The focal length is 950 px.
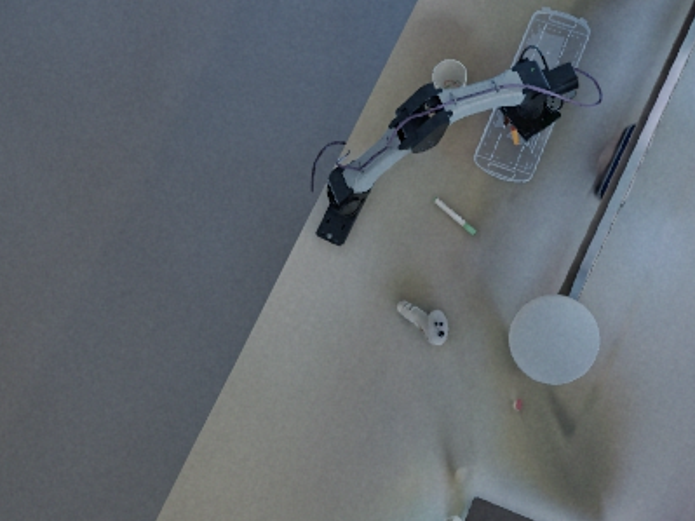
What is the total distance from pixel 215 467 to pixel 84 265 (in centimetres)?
121.2

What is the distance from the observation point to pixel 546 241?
2.140 meters

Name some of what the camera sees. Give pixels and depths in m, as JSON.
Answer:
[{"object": "white gadget", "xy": [432, 326], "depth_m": 2.115}]

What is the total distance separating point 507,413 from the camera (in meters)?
2.085

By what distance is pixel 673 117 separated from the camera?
2138mm

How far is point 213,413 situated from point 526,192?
0.883 metres

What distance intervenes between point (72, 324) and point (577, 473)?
1781 mm

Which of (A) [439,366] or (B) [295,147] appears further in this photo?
(B) [295,147]

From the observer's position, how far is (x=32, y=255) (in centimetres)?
319.7

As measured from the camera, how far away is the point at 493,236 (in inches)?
85.19

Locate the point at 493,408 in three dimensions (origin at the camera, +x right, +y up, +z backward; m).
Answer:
(0.323, -0.326, -2.093)

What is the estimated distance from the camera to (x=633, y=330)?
206.8cm

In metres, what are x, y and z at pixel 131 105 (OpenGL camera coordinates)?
(-0.731, 0.526, -3.234)

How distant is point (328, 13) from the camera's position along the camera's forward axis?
316.5cm

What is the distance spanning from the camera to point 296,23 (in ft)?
10.430

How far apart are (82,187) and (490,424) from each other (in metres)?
1.752

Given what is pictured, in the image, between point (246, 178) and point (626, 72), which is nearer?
point (626, 72)

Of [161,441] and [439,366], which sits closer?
[439,366]
